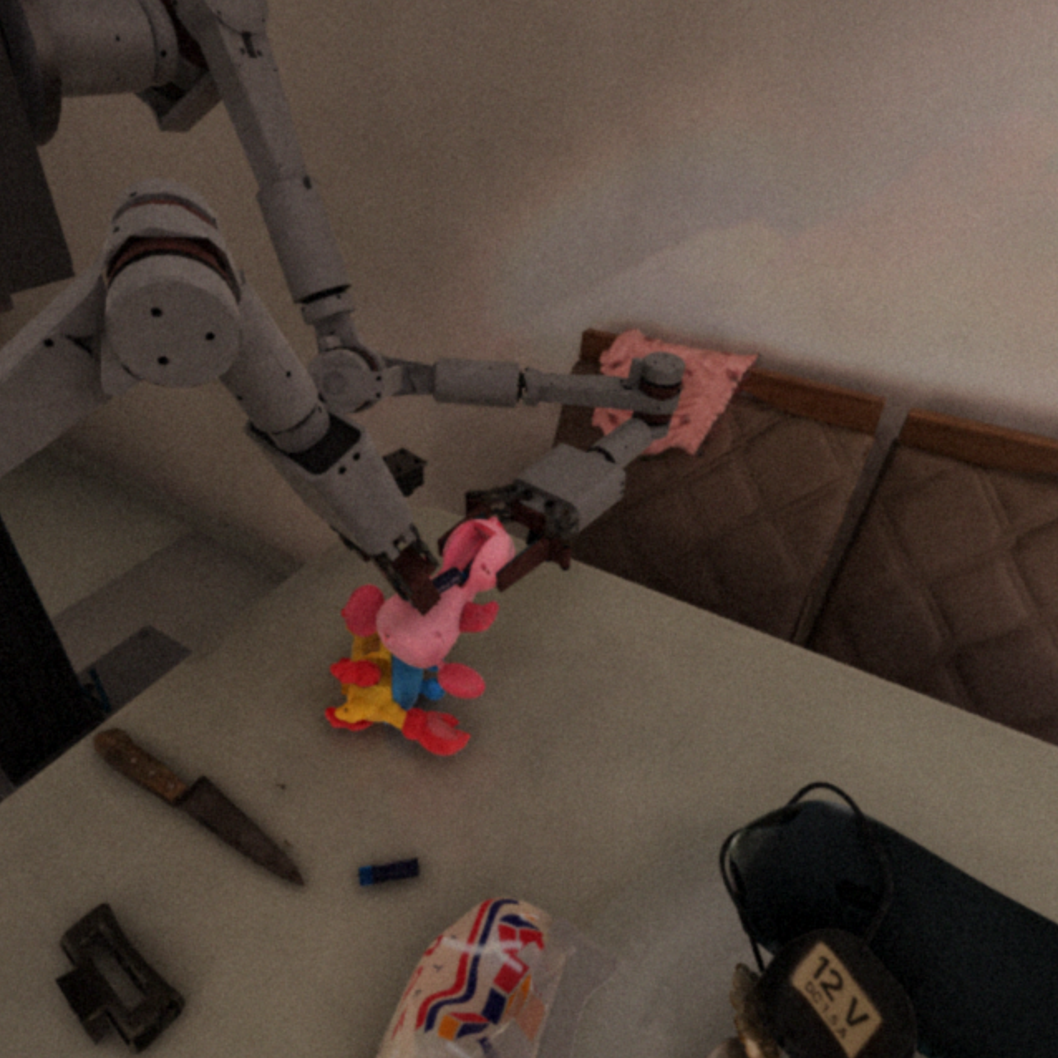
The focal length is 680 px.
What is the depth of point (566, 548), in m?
0.622
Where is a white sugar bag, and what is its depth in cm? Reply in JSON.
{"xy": [498, 1047], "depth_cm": 35.8}
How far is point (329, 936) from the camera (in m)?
0.530
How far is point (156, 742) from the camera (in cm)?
67.1
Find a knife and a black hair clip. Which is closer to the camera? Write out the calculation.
Knife: pixel (145, 771), depth ≈ 62.8 cm
Black hair clip: pixel (150, 1019), depth ≈ 45.8 cm
Compare the depths: 45.8 < 62.8
Answer: black hair clip
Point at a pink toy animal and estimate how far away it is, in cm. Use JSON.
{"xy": [393, 629], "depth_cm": 56.8}
